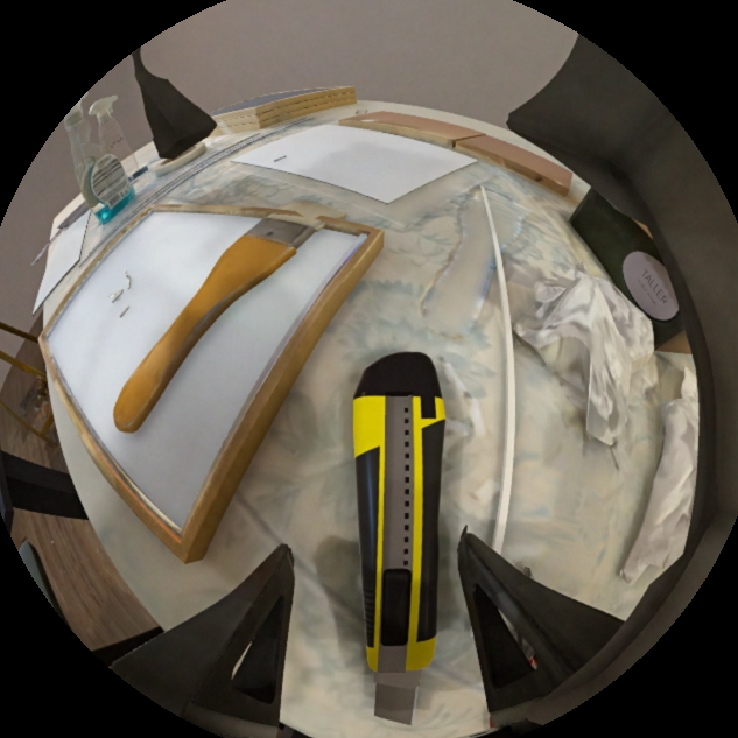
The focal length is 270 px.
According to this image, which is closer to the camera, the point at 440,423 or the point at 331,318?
the point at 440,423

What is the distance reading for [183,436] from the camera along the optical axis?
0.107 metres

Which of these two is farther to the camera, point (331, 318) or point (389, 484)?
point (331, 318)

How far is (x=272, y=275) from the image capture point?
15.0cm

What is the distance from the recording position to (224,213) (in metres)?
0.190

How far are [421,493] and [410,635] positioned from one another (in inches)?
2.30

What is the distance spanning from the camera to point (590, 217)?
179 mm

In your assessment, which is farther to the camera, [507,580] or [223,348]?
[223,348]

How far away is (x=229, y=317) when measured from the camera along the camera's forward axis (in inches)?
5.38

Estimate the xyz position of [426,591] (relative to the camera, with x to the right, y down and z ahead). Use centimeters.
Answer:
(2.0, 8.0, 7.3)

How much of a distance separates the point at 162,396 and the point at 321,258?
0.122m

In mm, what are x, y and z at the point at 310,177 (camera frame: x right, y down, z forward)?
(-60, -197, 229)

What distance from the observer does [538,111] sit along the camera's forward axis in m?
0.008

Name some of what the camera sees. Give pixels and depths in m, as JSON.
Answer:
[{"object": "flat brush", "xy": [133, 409], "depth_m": 0.106}, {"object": "crumpled white tissue", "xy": [575, 313], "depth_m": 0.097}, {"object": "white rectangular sheet", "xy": [401, 174], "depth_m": 0.229}, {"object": "wooden framed white board", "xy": [295, 348], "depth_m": 0.120}]

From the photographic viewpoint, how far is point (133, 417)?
103 millimetres

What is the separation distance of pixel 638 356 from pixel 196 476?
26.3cm

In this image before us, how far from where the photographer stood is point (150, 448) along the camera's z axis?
103 millimetres

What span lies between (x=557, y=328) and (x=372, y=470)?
0.105 metres
